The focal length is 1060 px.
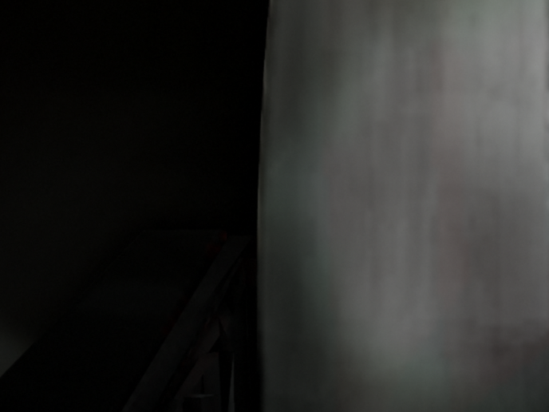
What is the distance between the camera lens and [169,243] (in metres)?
0.078

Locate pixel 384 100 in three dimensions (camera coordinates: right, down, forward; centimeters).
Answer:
(0.6, -0.6, 6.1)

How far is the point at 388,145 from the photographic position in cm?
6.2

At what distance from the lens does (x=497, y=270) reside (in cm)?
6.3

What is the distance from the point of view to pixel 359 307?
0.064m

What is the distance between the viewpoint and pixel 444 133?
6.1cm

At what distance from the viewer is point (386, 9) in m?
0.060

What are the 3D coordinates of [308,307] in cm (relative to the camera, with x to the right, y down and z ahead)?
(0.2, 0.6, 6.5)

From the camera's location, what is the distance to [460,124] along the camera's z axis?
0.200 feet

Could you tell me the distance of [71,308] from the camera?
65 millimetres

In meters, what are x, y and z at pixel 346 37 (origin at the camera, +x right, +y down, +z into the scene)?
(0.004, -0.010, 0.060)

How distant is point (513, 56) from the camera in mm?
60
